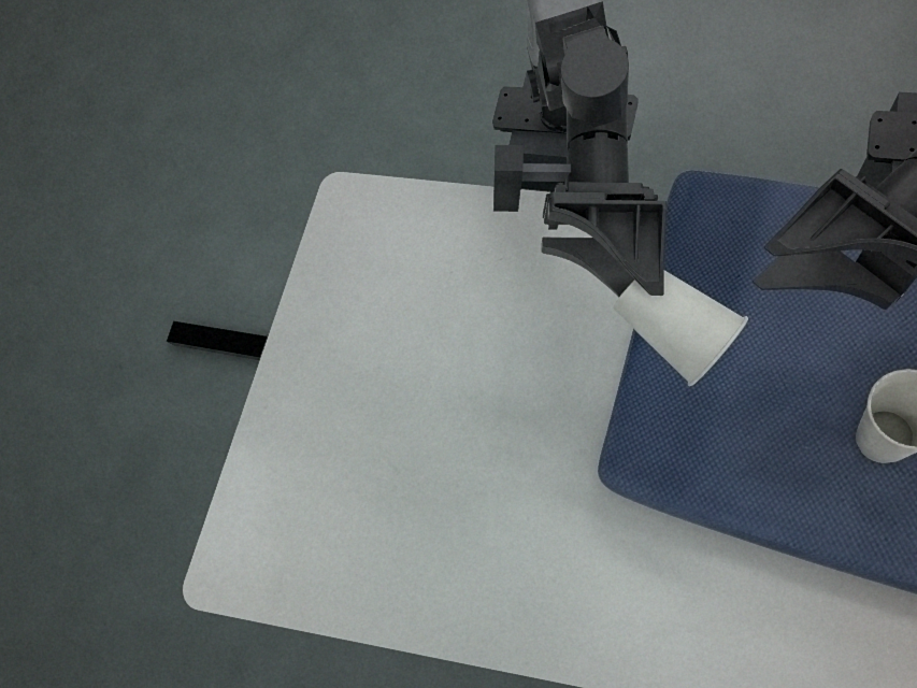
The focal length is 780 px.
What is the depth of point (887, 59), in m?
1.814
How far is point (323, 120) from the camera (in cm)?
209.5
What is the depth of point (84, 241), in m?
2.130
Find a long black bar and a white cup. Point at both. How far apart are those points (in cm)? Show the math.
Long black bar: pixel (181, 339), depth ≈ 192.2 cm
White cup: pixel (701, 321), depth ≈ 66.5 cm
Offset in the image plane ≈ 89.5 cm
Depth offset = 192.2 − 66.5 = 125.7 cm
Total distance = √(offset in the image plane² + depth offset²) = √(89.5² + 125.7²) = 154.3 cm
